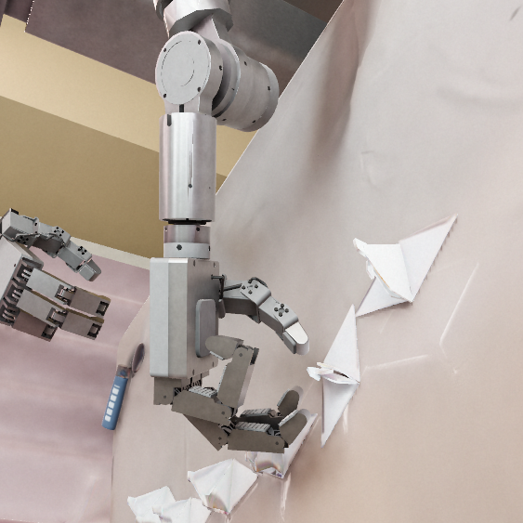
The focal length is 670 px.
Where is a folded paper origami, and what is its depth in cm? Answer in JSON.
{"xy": [334, 401], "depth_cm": 65.1}
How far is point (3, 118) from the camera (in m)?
2.09
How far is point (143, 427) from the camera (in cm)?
115.1
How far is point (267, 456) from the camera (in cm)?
70.1
